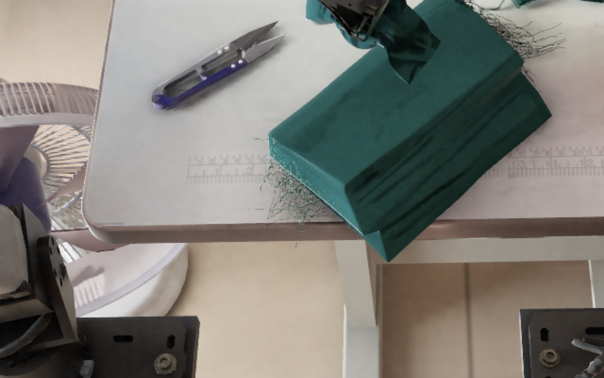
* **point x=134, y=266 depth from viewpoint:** 1.497 metres
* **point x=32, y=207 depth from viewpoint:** 1.295 metres
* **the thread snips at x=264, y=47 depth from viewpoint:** 0.997 metres
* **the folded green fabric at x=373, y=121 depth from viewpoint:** 0.887 metres
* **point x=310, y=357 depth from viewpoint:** 1.615 metres
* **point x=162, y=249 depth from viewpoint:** 1.468 metres
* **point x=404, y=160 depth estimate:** 0.883 metres
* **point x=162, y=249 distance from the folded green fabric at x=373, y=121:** 0.634 metres
